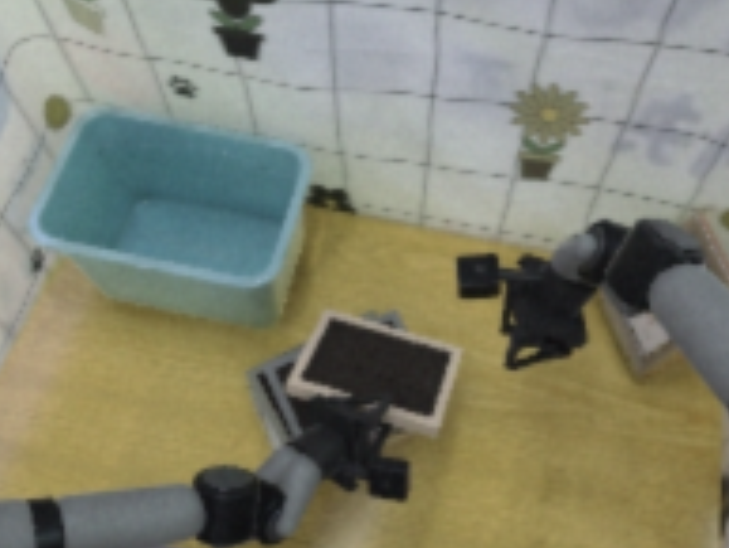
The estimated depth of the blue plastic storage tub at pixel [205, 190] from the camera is 111 cm.
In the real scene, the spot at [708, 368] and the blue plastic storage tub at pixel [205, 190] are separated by 79 cm, point to point.
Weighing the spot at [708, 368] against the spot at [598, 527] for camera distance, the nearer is the spot at [708, 368].
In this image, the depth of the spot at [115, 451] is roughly 97 cm.
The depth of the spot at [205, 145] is 102 cm.
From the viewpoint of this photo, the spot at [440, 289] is 108 cm away.
